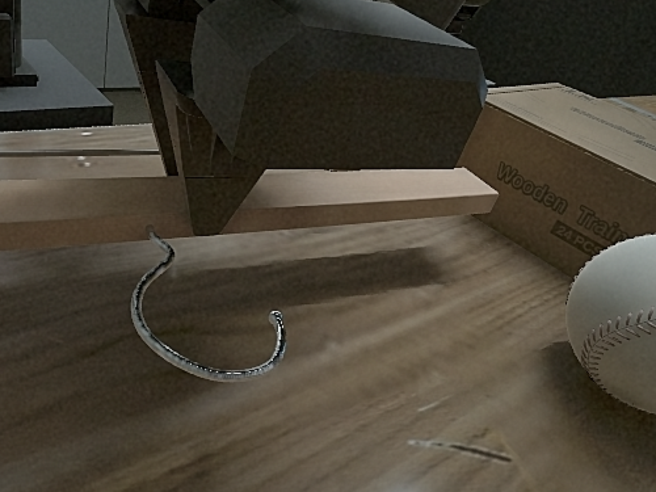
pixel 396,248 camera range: 312 mm
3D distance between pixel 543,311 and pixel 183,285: 184 mm
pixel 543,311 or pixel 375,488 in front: Pixel 375,488
